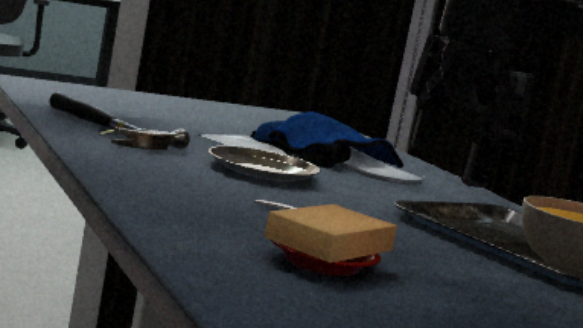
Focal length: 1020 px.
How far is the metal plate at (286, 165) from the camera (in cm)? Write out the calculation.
Real span ≈ 12.7 cm
Opposite edges: (210, 153), (314, 174)
Span in the image = √((314 - 210)² + (174 - 153)²) = 106 px
Depth = focal length × real span / span in the image = 1020 × 12.7 / 106 = 122.2 cm
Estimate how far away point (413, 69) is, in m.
1.82
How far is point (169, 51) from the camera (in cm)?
221.8
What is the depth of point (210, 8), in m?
2.14
